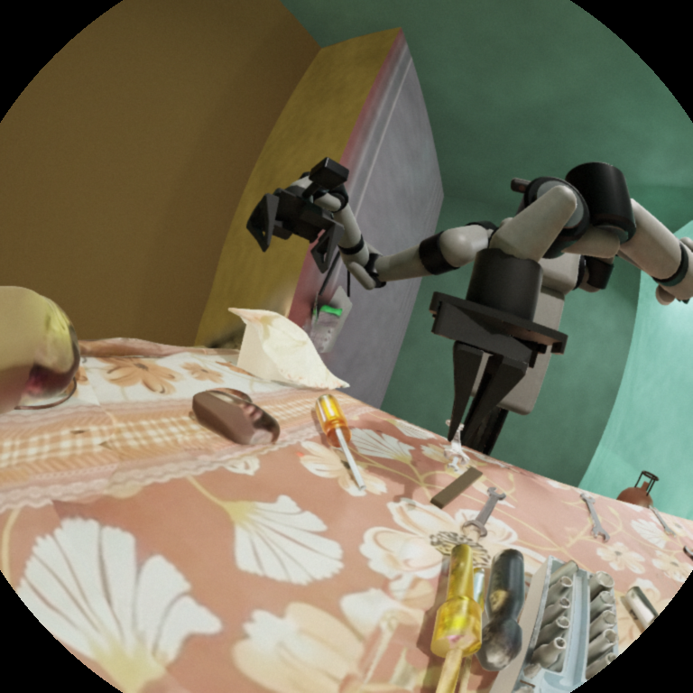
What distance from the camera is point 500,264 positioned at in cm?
17.1

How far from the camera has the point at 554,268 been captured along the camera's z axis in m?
0.458

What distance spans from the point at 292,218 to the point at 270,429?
1.058ft

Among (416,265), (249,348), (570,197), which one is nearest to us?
(570,197)

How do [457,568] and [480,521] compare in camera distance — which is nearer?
[457,568]

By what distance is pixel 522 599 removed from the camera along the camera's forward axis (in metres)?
0.082

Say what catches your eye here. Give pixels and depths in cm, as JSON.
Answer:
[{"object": "black thick screwdriver", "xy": [508, 609], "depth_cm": 7.8}, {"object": "orange screwdriver", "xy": [328, 404], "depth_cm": 30.7}]

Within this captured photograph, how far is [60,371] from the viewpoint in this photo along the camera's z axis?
5.50 inches

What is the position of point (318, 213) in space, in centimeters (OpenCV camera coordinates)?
(-4.1, -19.7, 38.9)

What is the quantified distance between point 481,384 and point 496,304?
73 millimetres

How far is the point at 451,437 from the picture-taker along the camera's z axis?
0.198 metres

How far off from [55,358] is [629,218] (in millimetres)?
457

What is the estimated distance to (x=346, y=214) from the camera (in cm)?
54.4

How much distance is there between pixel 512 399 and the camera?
1.703ft

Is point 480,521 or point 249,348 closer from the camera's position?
point 480,521

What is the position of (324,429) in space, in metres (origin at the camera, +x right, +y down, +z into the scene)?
(-0.022, 0.083, 0.278)

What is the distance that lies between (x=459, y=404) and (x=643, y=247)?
24.2cm

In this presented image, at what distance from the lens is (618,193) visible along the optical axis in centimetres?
12.5
